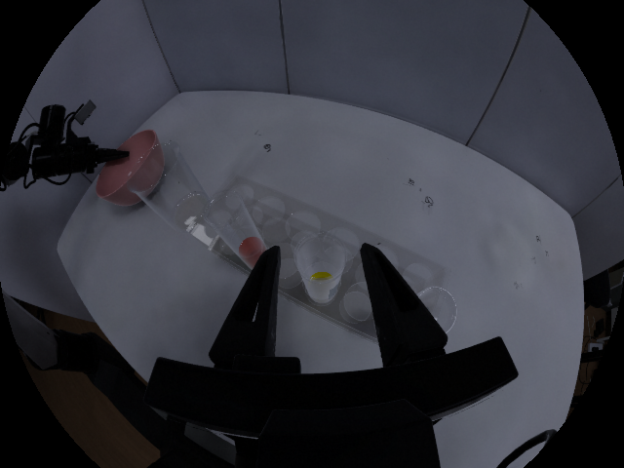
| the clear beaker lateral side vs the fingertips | Left. |
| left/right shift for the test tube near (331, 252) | Right 0.8 centimetres. |
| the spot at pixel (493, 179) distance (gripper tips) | 40.2 centimetres. |
